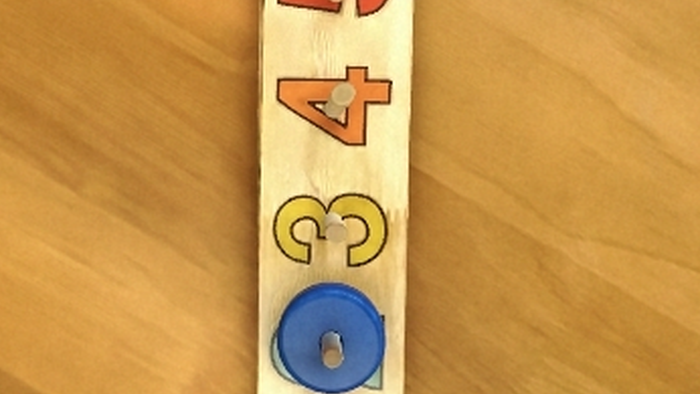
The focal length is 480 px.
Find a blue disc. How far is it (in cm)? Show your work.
Location: (344, 318)
Endpoints: (277, 338), (385, 338)
Size in the image = 385 − 277 = 108 px
True size ≈ 3.8 cm
Distance = focal length × true size ÷ size in the image = 480 × 3.8 ÷ 108 = 16.9 cm
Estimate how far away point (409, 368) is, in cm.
19.0
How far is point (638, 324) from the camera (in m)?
0.188
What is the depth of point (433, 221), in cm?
18.8
